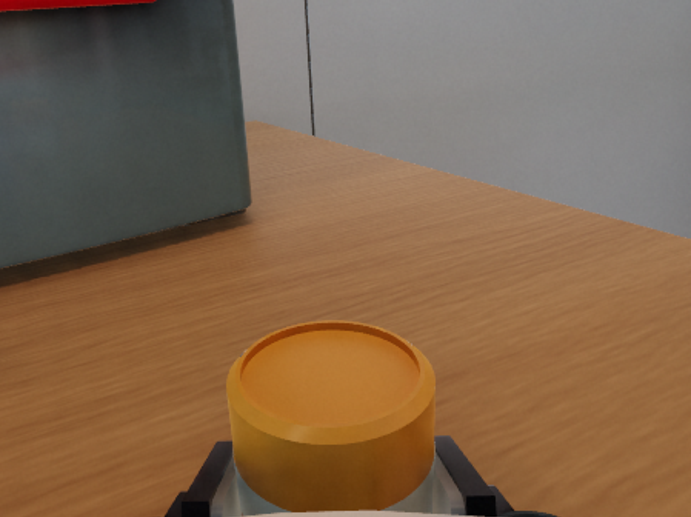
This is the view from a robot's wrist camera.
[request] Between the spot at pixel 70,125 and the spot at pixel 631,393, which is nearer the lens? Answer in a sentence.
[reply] In this photo, of the spot at pixel 631,393 and the spot at pixel 70,125, the one closer to the camera is the spot at pixel 631,393.
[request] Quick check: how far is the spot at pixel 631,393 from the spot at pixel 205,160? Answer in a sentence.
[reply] The actual distance between the spot at pixel 631,393 and the spot at pixel 205,160 is close to 27.1 centimetres.
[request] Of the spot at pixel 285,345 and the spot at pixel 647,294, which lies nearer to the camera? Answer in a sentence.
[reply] Between the spot at pixel 285,345 and the spot at pixel 647,294, the one that comes first in depth is the spot at pixel 285,345.
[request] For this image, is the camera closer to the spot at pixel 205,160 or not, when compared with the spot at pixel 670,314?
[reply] No
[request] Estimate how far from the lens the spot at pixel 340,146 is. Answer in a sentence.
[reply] The camera is separated from the spot at pixel 340,146 by 64.7 centimetres.
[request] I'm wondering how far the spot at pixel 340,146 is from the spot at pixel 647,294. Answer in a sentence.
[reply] The distance separating the spot at pixel 647,294 and the spot at pixel 340,146 is roughly 39.9 centimetres.
